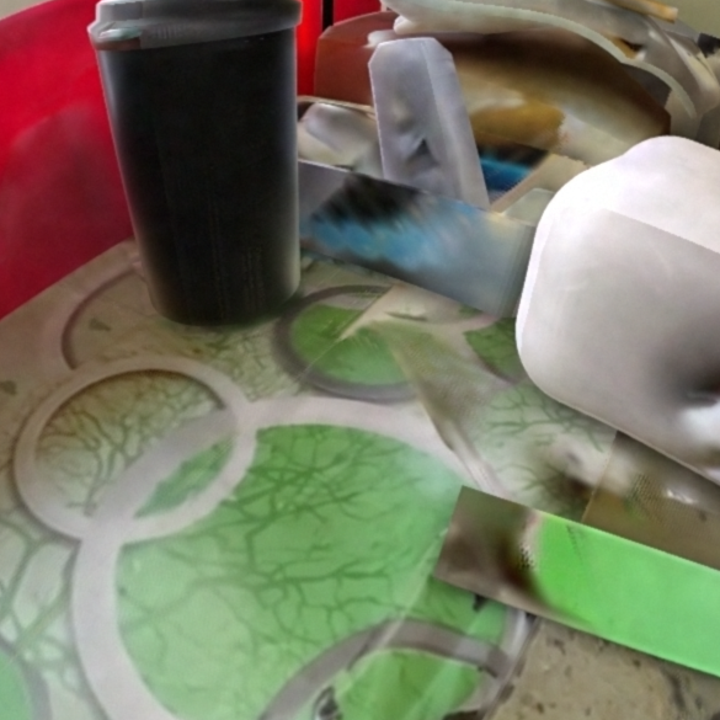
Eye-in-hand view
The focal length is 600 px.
(1) Tell me if the green strip seen at (553, 575) is nearer to the camera than 330 mm.
Solution: yes
(2) What depth does the camera see the white rounded box seen at (702, 361) at? [millimetres]
Solution: 168
(3) the spot at (35, 411) further from lens than the black lidded container seen at (150, 28)
Solution: yes
(4) Please compare the black cylindrical container seen at (236, 101) and the spot at (581, 702) and say which is nearer to the camera.
Solution: spot at (581, 702)
(5) Report the depth value at the spot at (563, 207). [millimetres]
Solution: 182
